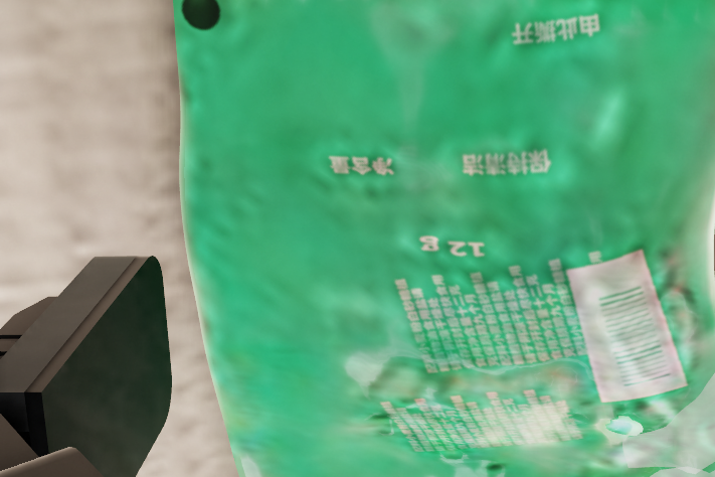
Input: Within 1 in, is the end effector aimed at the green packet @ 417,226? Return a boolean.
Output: True
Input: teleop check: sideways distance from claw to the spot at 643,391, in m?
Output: Looks like 0.019 m to the right.
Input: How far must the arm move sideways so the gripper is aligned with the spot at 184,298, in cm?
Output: Looks like 5.3 cm to the left.
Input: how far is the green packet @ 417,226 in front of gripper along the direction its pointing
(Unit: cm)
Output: Approx. 1.6 cm.
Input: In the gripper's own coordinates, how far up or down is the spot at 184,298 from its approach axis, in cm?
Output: It's 1.6 cm down in the gripper's frame.
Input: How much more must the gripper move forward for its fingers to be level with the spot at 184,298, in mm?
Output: The spot at 184,298 is 38 mm ahead.
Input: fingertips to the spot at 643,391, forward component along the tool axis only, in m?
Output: 0.018 m along the approach axis.
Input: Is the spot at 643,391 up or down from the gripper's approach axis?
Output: Go down.
